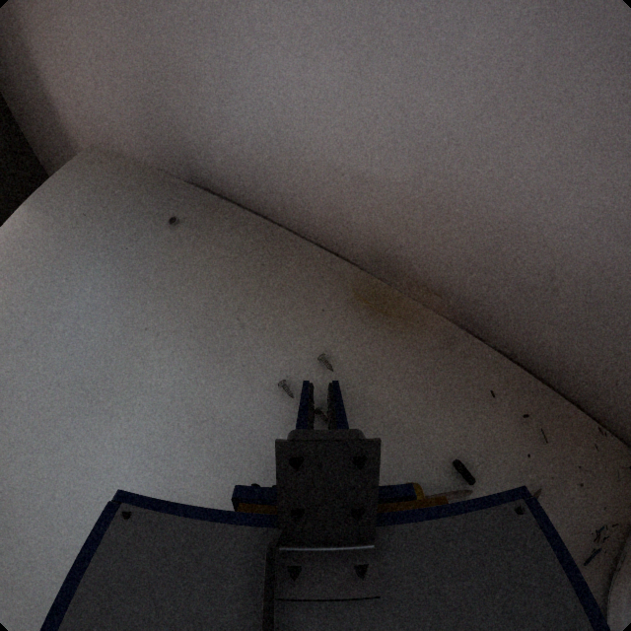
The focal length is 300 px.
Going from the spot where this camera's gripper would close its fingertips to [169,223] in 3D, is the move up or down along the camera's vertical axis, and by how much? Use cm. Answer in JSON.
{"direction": "up", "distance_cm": 14.7}

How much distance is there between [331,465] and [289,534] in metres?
0.03

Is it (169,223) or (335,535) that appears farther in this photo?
(169,223)

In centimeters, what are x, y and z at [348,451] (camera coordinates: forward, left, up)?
(7.2, -0.8, -3.4)

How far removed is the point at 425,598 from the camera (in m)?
0.05

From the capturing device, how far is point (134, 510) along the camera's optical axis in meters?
0.07

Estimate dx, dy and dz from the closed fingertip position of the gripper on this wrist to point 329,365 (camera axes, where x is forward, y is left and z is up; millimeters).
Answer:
(27, -7, 17)

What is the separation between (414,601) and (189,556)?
64 millimetres

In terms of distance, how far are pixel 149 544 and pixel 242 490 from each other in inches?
1.55

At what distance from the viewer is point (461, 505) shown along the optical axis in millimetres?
80

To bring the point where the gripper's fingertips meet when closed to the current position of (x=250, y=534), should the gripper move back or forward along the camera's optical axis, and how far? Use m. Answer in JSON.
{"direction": "back", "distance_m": 0.111}

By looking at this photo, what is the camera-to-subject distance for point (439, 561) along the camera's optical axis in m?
0.06

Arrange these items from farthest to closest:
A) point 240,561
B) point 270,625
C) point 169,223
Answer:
point 169,223, point 240,561, point 270,625

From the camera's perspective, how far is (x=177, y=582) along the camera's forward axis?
2.13 inches

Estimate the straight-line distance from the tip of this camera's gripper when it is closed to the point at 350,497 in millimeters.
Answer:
115

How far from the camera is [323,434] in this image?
0.274ft

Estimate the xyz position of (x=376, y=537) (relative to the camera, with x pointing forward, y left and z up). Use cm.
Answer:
(7.3, -1.8, -6.7)

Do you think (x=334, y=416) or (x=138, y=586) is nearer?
(x=138, y=586)

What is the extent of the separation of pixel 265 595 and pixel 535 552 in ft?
0.26

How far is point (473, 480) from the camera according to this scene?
169 millimetres

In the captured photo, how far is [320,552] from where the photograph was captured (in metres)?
0.07

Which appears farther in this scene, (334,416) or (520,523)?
(334,416)

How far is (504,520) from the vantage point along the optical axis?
7.0 centimetres

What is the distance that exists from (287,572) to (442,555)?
4.4 cm

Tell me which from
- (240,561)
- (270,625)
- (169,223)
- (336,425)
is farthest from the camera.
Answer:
(169,223)

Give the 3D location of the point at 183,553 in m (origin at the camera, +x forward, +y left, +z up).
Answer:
(0.064, 0.039, -0.070)
